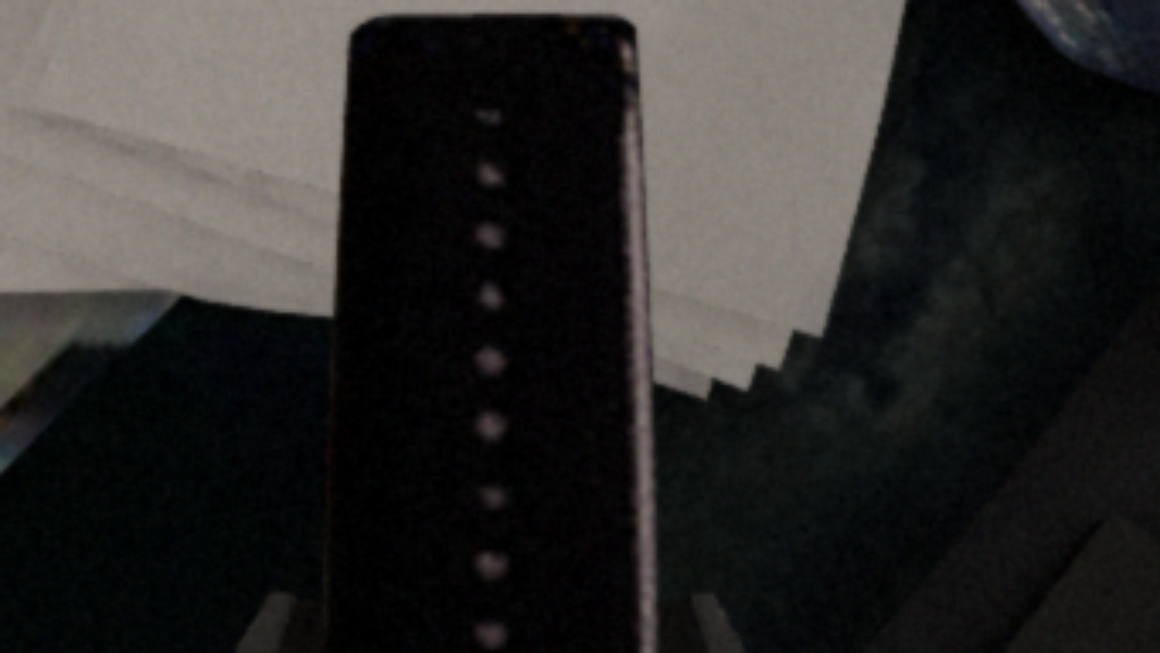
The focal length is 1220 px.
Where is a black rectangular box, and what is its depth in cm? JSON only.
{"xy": [447, 586], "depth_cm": 16.6}
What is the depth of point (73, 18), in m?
0.368
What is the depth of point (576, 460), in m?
0.172
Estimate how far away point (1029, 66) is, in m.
0.366
